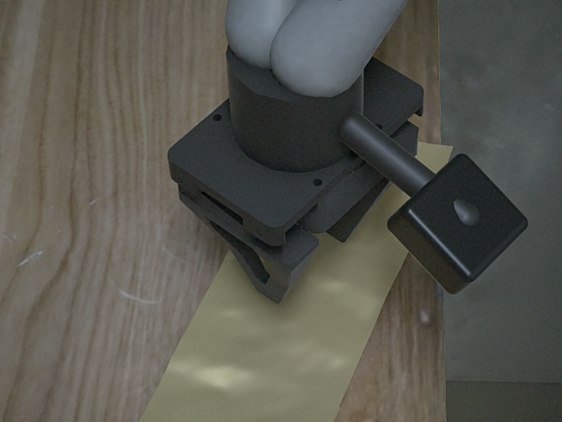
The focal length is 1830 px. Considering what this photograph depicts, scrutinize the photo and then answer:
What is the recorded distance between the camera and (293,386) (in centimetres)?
83.4

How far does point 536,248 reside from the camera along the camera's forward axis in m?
1.702

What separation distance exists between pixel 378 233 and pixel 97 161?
150mm

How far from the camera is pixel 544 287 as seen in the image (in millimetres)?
1747

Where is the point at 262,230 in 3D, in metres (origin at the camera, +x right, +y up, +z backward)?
(-0.008, -0.008, -0.760)

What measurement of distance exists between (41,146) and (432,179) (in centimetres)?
26.3

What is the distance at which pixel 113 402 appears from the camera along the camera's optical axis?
83.4 cm

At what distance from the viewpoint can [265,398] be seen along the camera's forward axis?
0.830m

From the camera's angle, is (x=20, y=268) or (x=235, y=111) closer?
(x=235, y=111)

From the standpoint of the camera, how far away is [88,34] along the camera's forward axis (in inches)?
38.63

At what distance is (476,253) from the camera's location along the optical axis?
2.418 ft

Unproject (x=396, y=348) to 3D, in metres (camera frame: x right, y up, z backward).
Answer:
(0.054, -0.064, -0.850)

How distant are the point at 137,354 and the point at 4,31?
22.6 centimetres

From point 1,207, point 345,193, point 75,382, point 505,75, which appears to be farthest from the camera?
point 505,75

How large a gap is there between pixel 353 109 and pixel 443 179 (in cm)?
4.9

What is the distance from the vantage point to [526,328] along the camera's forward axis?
1799 millimetres

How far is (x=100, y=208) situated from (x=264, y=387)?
0.446 ft

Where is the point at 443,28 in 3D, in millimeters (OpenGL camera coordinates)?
(132, 148, -1487)

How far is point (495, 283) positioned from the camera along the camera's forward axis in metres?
1.745

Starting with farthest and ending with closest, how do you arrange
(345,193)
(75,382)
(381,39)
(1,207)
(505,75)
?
(505,75) > (1,207) > (75,382) > (345,193) > (381,39)

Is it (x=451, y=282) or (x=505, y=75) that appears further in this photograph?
(x=505, y=75)

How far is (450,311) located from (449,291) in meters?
1.040
